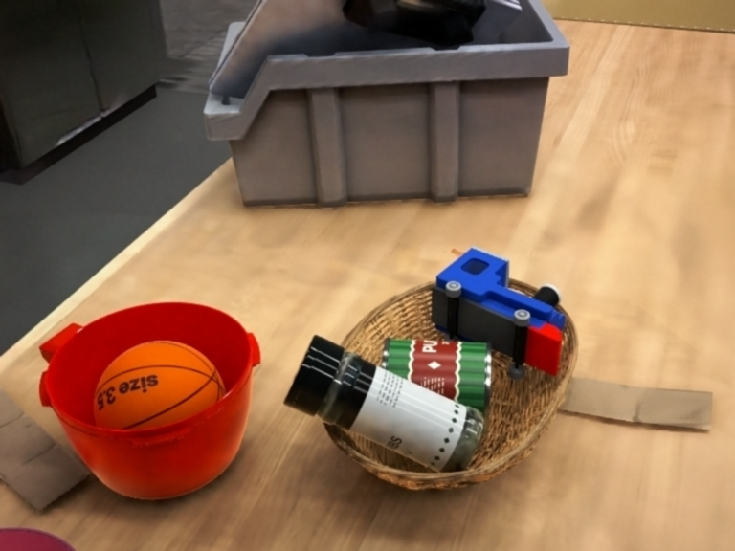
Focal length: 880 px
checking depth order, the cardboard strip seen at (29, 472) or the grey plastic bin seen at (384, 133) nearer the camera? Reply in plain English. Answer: The cardboard strip is the nearer one.
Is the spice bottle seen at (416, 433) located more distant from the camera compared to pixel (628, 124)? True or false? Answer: False.
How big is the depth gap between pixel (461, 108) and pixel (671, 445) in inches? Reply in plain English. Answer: 9.6 inches, approximately.
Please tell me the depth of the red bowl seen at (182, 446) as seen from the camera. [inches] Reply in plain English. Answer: Maybe 22.0 inches.
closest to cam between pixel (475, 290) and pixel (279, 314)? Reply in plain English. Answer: Pixel (475, 290) is the nearer one.
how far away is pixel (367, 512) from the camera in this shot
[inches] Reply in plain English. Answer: Estimated at 23.1 inches.
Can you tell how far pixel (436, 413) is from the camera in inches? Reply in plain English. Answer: It's roughly 21.8 inches from the lens.
